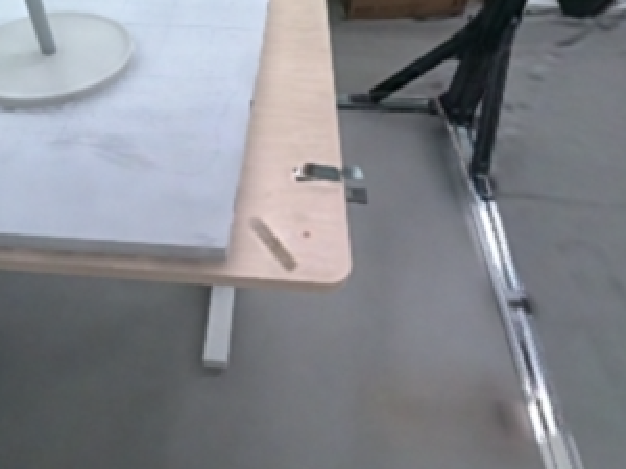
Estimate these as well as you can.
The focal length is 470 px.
Prompt: Is the white stand located at <55, 55> located more distant from the camera compared to the surface at <3, 136>?
Response: Yep

Prompt: Which of these is closer to the viewer: the surface at <61, 94> or the surface at <512, 176>?
Response: The surface at <61, 94>

Prompt: The white board located at <167, 171> or the surface at <359, 61>: which one is farther away from the camera?
Response: The surface at <359, 61>

Prompt: Given the surface at <311, 94> and the surface at <251, 201>, return the one closer to the camera.
Response: The surface at <251, 201>

Prompt: what is distance of the surface at <364, 132> to the camera
Report lengths in centimeters.
Response: About 153.0cm

Prompt: What's the length of the vector from the white board located at <167, 171> to the white stand located at <55, 55> (centimeters)?
Response: About 25.2cm

